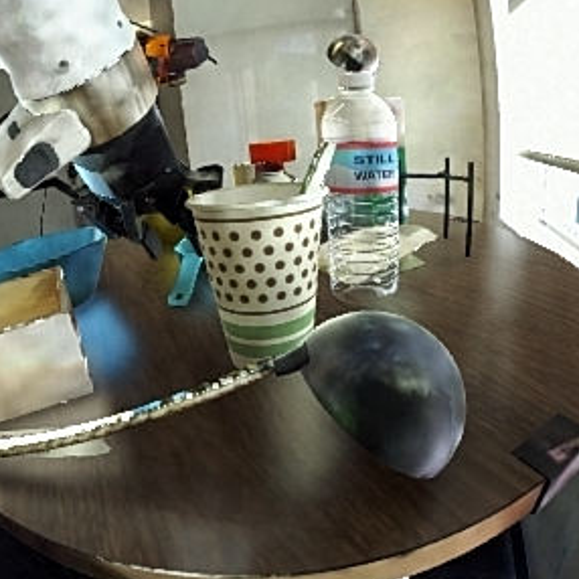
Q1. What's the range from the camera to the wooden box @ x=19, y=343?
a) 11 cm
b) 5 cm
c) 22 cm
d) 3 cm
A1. c)

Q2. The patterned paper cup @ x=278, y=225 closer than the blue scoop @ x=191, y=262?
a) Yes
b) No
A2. a)

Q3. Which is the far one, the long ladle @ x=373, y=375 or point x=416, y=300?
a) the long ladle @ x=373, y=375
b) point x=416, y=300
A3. b)

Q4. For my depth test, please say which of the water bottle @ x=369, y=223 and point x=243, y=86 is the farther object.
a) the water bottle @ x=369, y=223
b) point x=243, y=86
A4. b)

